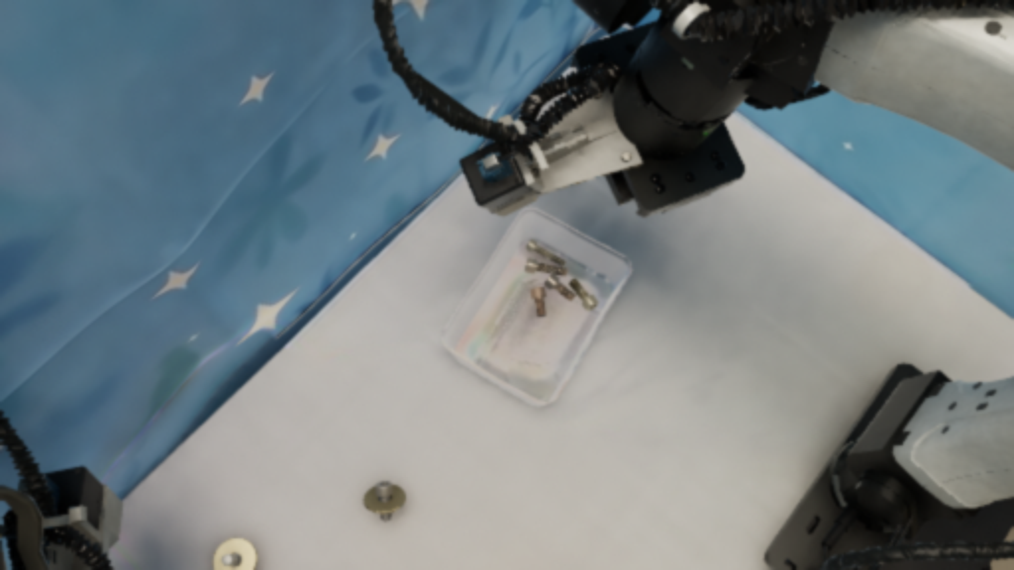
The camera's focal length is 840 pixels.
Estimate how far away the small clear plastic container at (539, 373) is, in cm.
69.5
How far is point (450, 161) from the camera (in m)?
0.724
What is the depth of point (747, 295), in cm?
71.9
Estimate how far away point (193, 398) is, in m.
0.657
